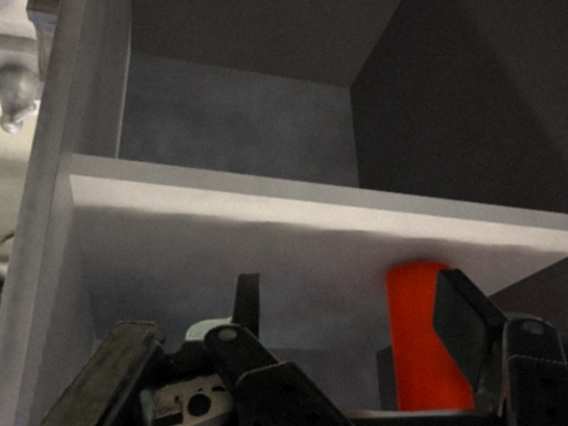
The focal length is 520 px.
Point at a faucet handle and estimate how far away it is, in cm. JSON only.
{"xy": [20, 101], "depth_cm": 41.0}
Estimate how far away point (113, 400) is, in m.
0.094
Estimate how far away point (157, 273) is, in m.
0.280
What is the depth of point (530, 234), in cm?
24.0
